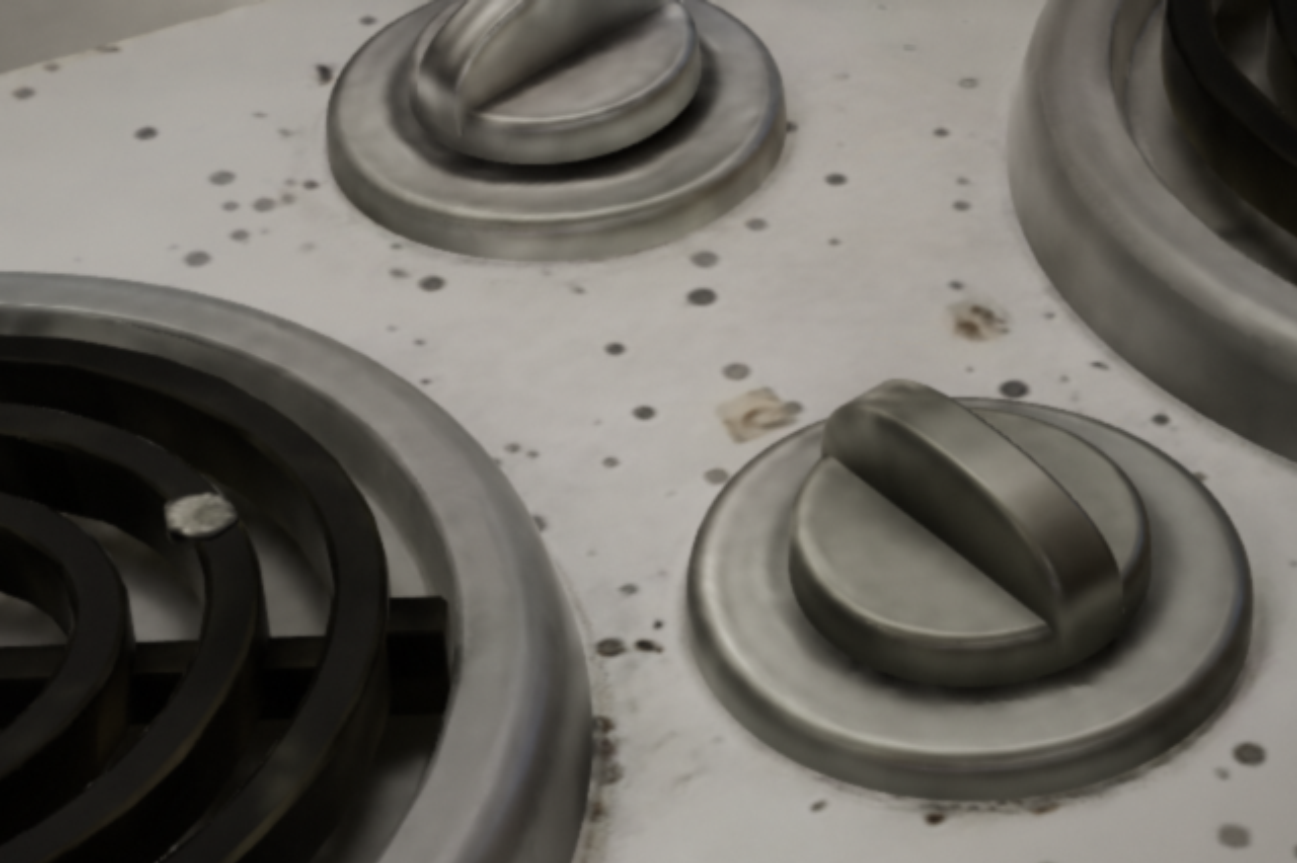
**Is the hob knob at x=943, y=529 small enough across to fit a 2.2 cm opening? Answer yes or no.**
No

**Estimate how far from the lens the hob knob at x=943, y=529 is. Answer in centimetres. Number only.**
29.5

